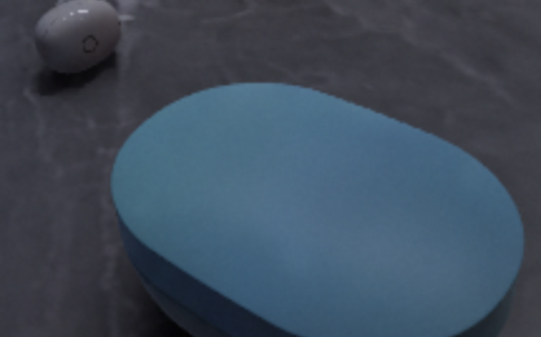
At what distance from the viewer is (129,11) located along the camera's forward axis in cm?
17.9

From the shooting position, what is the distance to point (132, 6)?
0.594ft

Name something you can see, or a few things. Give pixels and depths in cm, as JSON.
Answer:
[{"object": "white earbud", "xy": [94, 33], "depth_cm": 15.1}, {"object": "light blue charging case", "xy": [250, 222], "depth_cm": 8.0}]

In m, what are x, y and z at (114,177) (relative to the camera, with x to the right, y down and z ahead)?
(-0.022, 0.001, 0.091)

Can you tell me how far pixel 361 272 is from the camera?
0.073 m

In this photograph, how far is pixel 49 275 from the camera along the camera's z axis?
11.1 cm

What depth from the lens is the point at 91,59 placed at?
15.4 cm

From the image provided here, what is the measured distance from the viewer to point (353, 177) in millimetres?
84

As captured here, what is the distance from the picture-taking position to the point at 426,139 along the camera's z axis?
0.300ft

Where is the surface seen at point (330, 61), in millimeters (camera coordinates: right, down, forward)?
(14, -25, 154)

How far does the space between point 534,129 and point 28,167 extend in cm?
10.5

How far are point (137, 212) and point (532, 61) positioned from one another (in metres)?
0.105

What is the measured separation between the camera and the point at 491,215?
0.263 ft
